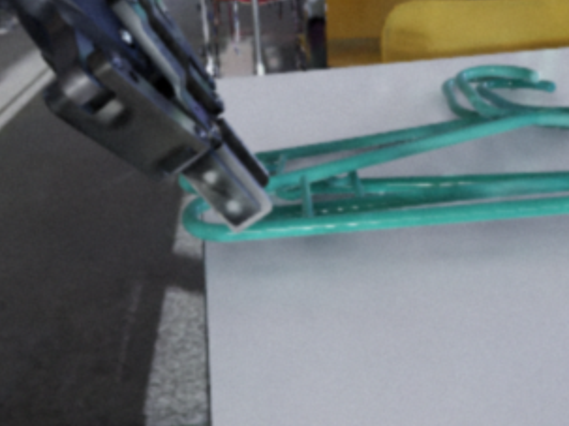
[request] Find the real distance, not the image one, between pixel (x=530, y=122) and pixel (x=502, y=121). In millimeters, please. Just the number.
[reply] 21
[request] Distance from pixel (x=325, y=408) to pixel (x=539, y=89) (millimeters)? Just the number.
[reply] 399
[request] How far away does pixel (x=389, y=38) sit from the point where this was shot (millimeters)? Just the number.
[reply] 865
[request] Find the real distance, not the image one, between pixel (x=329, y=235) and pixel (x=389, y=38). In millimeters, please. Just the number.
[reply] 573
